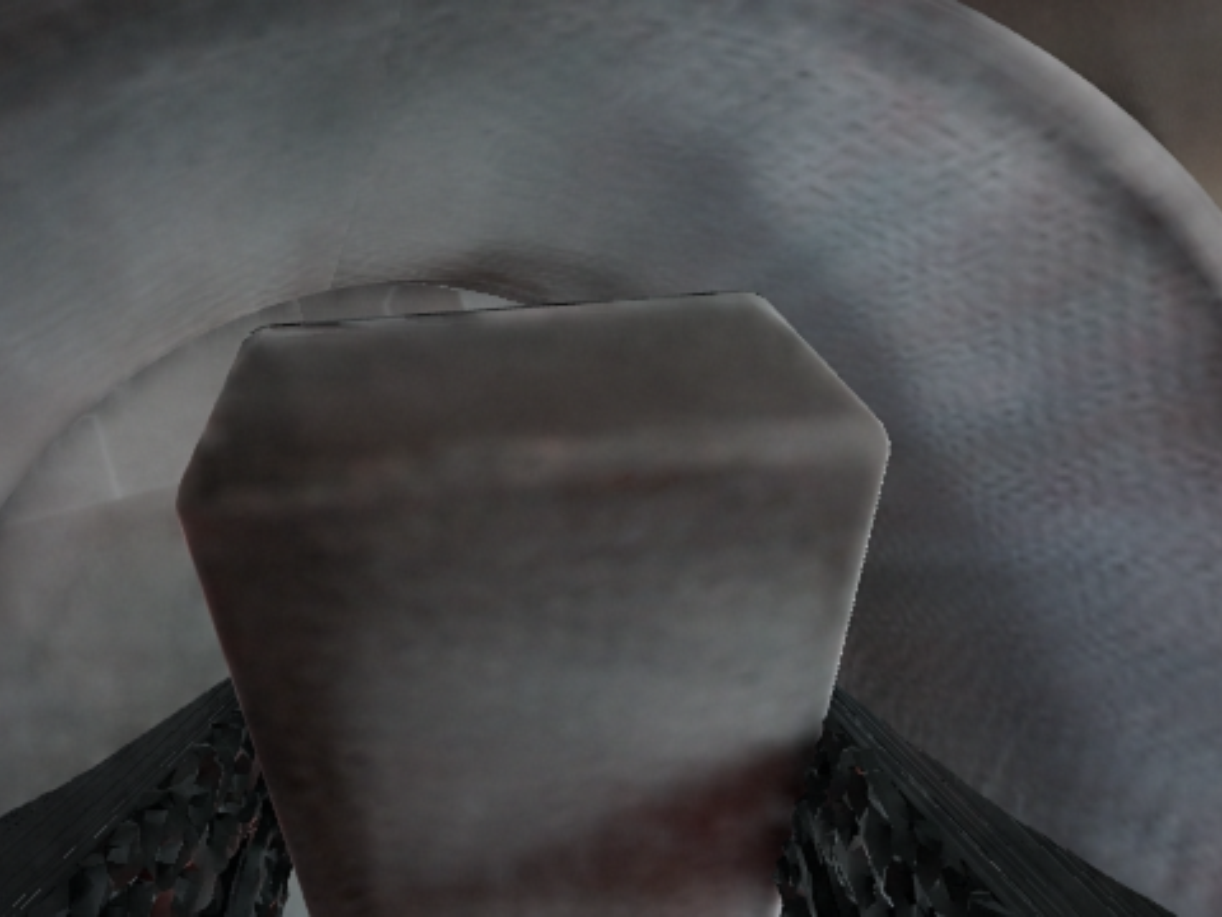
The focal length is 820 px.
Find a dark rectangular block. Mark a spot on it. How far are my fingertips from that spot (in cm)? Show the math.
Where the fingertips would meet: at (539, 688), depth ≈ 10.1 cm
Dark rectangular block: at (604, 717), depth ≈ 7.5 cm
Forward = object depth − fingertip depth = 7.5 − 10.1 = -2.6 cm
Right of the fingertips ≈ 0.6 cm
Down from the fingertips ≈ -0.5 cm
Straight-line distance = √(forward² + right² + down²) = √((-2.6)² + 0.6² + (-0.5)²) = 2.7 cm
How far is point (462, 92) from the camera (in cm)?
14.6
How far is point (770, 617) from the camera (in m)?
0.07
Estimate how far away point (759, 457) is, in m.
0.06
